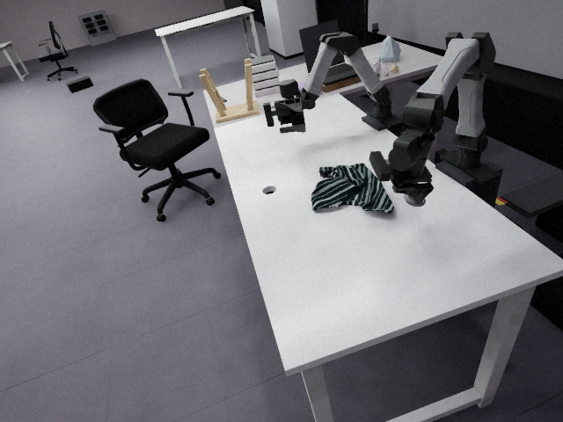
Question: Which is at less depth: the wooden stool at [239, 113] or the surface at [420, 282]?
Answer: surface at [420, 282]

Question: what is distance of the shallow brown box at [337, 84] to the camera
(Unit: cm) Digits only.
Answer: 196

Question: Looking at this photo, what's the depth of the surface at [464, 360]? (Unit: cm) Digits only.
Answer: 143

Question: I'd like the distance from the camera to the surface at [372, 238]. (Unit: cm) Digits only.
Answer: 101

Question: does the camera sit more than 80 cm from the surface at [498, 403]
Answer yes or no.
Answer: Yes

